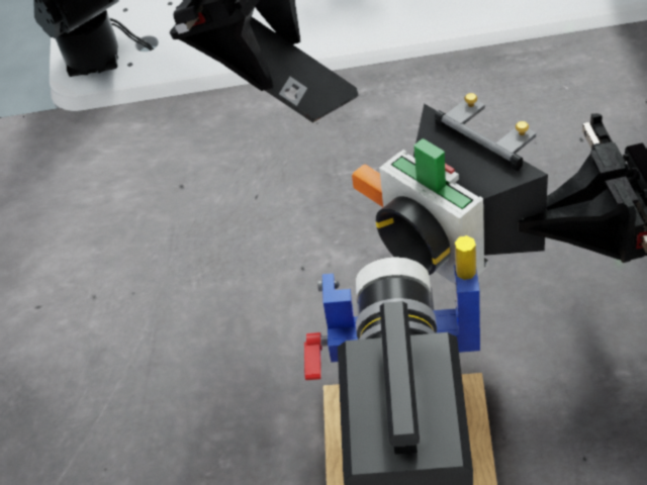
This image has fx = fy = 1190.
Pick the nearer of the spot at pixel (463,18) and the ring near (423,240).
The ring near (423,240)
Which has the lower depth value, the cap near (378,273) or the spot at pixel (264,248)?
The cap near (378,273)
How far is the housing near (473,216) away from the cap near (378,273)? [mm]
82 millimeters
Estimate how far from the lens the housing near (473,216) is. [mm]
866 millimeters
Guess how far the spot at pixel (71,241) is from the lens. [mm]
1141 millimeters
What distance is there between the ring near (423,240) and the spot at pixel (264,248)? [mm]
230 millimeters
Please determine how far apart the spot at pixel (220,316) and the spot at pixel (275,171) are. [mm]
178 millimeters
Tell me how far into the scene the spot at pixel (220,316) sits, measured from the camera. [mm]
1066 millimeters
